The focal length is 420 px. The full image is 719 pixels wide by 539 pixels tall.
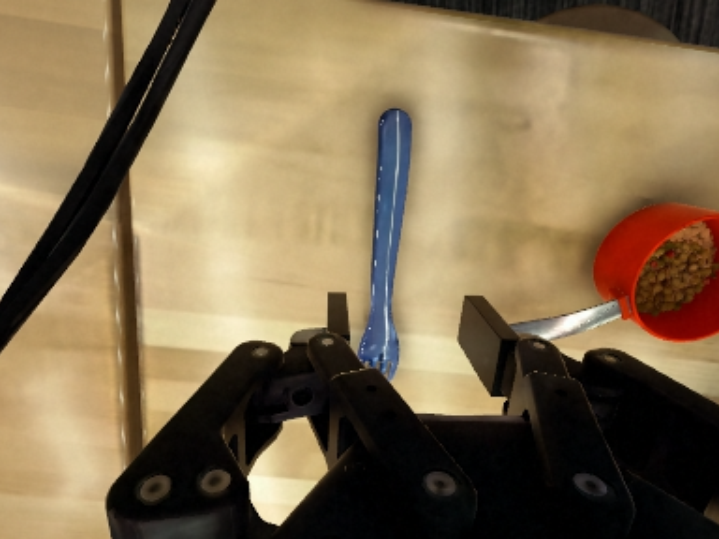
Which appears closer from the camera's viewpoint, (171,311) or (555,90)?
(555,90)

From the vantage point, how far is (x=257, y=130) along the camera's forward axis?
0.728 ft

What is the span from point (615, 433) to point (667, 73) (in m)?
0.203

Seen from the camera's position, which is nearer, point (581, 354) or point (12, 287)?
point (12, 287)

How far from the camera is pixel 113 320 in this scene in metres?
0.252

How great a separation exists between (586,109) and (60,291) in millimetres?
320

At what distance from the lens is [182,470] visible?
2.87 inches

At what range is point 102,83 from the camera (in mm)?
204

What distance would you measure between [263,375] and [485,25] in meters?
0.206

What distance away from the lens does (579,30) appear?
22.1 centimetres

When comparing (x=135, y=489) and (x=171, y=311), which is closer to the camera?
(x=135, y=489)

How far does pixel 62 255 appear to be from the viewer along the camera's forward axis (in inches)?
3.23

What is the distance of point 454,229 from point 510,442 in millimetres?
174

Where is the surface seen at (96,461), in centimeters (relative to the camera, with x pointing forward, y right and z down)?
(29.0, -19.2, 14.0)

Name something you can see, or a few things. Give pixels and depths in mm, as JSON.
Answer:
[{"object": "red measuring cup", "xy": [615, 262], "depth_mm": 247}, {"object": "blue plastic utensil", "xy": [392, 141], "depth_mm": 223}, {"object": "small round grains", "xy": [706, 242], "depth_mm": 259}]

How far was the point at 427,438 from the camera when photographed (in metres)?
0.080

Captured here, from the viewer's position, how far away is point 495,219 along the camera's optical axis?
252 mm

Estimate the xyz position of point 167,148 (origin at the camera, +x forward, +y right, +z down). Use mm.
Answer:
(221, -106, -66)
